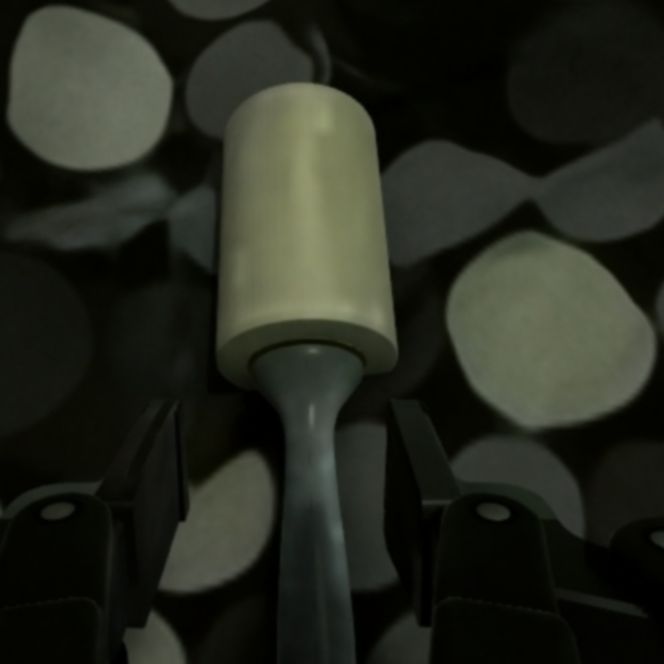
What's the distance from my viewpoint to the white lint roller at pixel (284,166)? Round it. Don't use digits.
Nine inches
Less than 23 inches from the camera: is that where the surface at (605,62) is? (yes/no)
Yes
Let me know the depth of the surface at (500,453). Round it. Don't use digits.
Nine inches
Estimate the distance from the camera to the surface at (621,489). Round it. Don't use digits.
Nine inches
